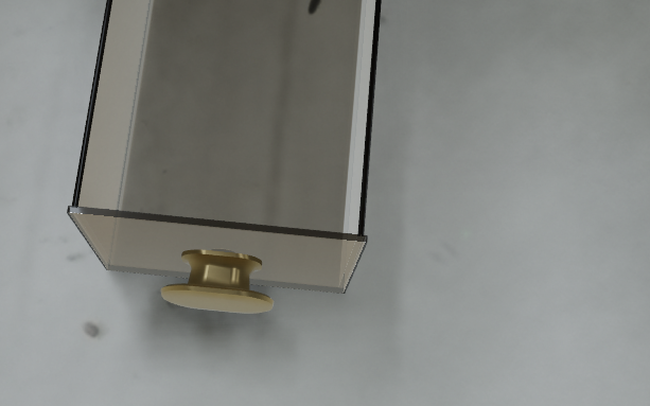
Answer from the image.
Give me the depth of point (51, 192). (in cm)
That's 28.9 centimetres.
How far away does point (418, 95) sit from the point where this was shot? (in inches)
12.1 inches, roughly.
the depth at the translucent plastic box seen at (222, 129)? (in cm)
Looks like 29.7 centimetres.
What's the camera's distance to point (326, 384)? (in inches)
Depth: 10.9 inches.
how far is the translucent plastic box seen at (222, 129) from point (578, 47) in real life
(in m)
About 0.128 metres.
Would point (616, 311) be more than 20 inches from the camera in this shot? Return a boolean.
False
